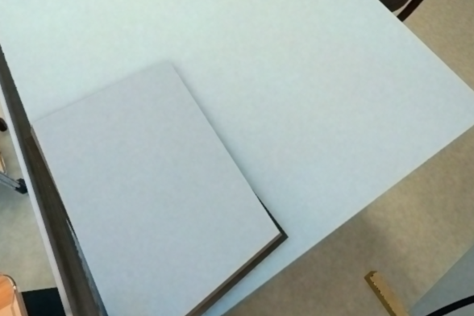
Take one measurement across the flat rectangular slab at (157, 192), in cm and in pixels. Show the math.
True size ~ 31.0 cm
Edges: (108, 88), (211, 306)
Size in the image = sqrt((211 - 108)**2 + (306 - 88)**2) = 241 px
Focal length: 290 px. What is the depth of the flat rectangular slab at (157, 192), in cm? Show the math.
Distance = focal length * true size / size in the image = 290 * 31.0 / 241 = 37.3 cm
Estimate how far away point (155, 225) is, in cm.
35.1
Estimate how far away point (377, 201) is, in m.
1.180
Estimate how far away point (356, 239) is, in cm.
109.8
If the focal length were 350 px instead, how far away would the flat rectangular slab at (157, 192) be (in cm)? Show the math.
Distance = focal length * true size / size in the image = 350 * 31.0 / 241 = 45.0 cm
